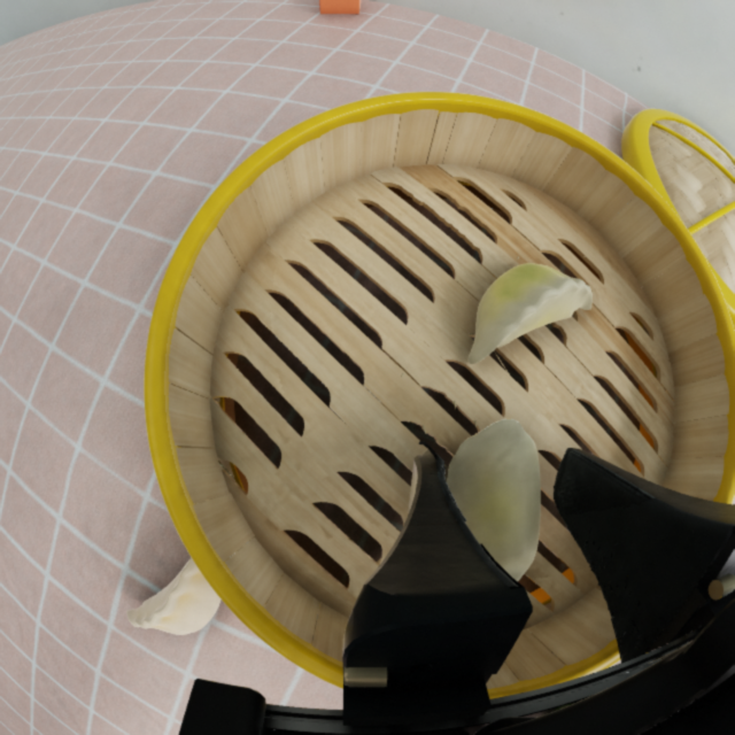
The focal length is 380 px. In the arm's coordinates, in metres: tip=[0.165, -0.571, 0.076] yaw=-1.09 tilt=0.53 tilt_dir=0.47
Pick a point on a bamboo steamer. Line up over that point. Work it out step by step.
Bamboo steamer: at (533, 177)
Spot straight below the gripper: (491, 474)
Gap right in the picture ~ 0.033 m
Gap up in the picture ~ 0.130 m
Picture right, in the arm's axes = (cos(yaw), sin(yaw)) = (cos(-1.09), sin(-1.09)) = (0.462, -0.887)
Picture up, in the arm's axes = (-sin(yaw), cos(yaw)) = (0.887, 0.462)
Move = gap right * picture right + gap up * picture up = 0.033 * (0.462, -0.887) + 0.130 * (0.887, 0.462) = (0.131, 0.031) m
Target = tip + move = (0.165, -0.571) + (0.131, 0.031) = (0.296, -0.540) m
Distance to move = sqrt(0.131**2 + 0.031**2) = 0.135 m
Lined up before the move (within 0.02 m)? 0.135 >= 0.02, so no
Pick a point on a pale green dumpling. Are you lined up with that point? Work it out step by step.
Pale green dumpling: at (527, 300)
Spot straight below the gripper: (491, 474)
Gap right in the picture ~ 0.007 m
Gap up in the picture ~ 0.056 m
Picture right, in the arm's axes = (cos(yaw), sin(yaw)) = (cos(-1.09), sin(-1.09)) = (0.462, -0.887)
Picture up, in the arm's axes = (-sin(yaw), cos(yaw)) = (0.887, 0.462)
Move = gap right * picture right + gap up * picture up = 0.007 * (0.462, -0.887) + 0.056 * (0.887, 0.462) = (0.053, 0.020) m
Target = tip + move = (0.165, -0.571) + (0.053, 0.020) = (0.218, -0.551) m
Distance to move = sqrt(0.053**2 + 0.020**2) = 0.057 m
Lined up (within 0.02 m)? 0.057 >= 0.02, so no
